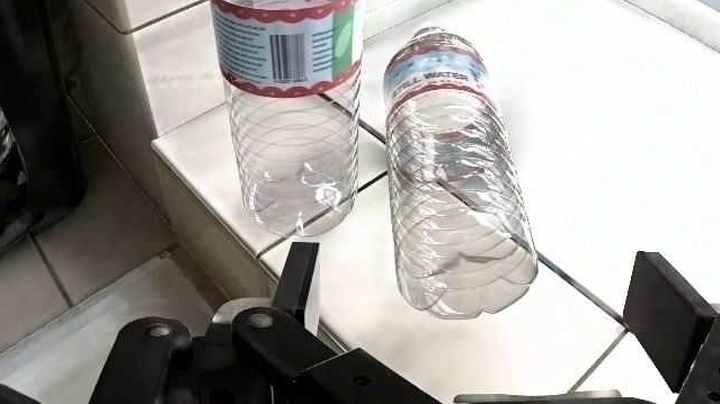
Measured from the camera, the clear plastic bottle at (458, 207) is 10 inches away.
